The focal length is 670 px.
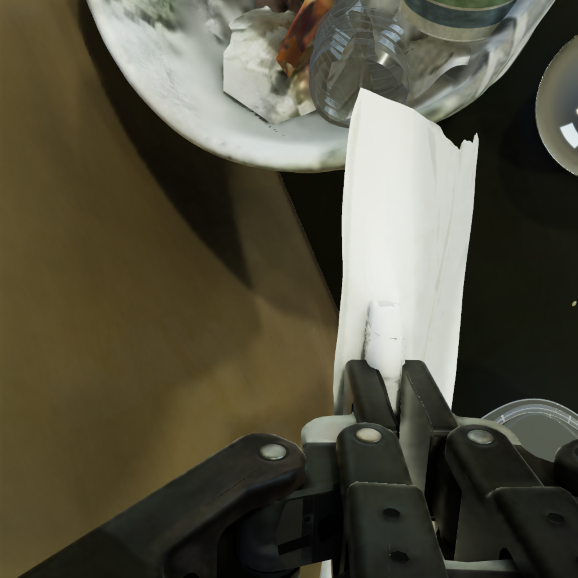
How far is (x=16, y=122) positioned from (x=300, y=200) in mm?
342

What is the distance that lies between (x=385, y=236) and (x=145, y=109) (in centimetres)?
36.0

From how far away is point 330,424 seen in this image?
13.7 cm

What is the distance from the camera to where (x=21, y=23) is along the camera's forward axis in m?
0.396

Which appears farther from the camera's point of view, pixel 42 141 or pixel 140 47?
pixel 140 47

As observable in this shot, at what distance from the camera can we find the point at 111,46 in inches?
15.68

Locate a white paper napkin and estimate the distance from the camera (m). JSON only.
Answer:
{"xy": [386, 249], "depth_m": 0.175}

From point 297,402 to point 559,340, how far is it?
25.1 cm

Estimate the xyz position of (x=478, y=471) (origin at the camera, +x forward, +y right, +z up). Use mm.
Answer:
(112, 32, -31)

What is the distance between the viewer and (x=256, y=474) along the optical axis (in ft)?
0.361

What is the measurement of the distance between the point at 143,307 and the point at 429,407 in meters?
0.291

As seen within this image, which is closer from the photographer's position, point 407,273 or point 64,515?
point 407,273

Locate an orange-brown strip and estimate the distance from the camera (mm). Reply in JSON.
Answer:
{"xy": [300, 25], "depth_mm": 411}

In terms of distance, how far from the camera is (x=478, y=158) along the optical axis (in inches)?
23.58

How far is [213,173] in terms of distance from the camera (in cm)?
55.0

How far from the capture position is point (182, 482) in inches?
4.18

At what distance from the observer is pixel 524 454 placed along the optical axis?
12.9cm

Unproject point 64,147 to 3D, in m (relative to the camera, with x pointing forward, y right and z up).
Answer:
(0.392, -0.132, 0.083)

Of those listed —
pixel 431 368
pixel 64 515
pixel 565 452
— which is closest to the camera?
pixel 565 452
